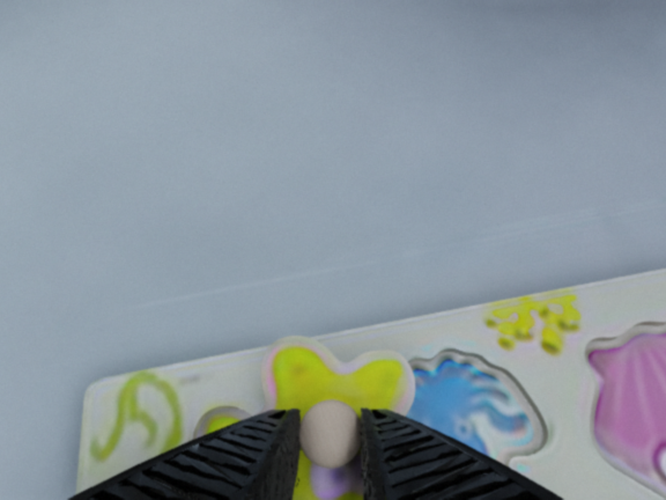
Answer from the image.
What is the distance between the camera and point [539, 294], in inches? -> 5.8 inches
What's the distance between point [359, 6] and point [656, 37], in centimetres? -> 15.2 centimetres
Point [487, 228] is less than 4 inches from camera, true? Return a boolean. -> false
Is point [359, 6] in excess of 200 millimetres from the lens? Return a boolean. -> true
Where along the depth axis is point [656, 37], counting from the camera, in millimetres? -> 218 millimetres
